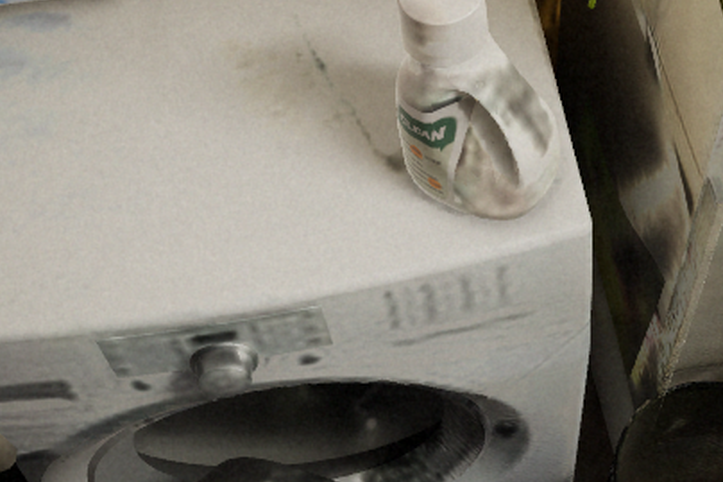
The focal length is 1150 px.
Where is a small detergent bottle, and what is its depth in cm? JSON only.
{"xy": [498, 129], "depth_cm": 98.2}
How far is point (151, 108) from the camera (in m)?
1.124
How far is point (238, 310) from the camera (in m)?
0.997
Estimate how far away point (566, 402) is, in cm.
126.9
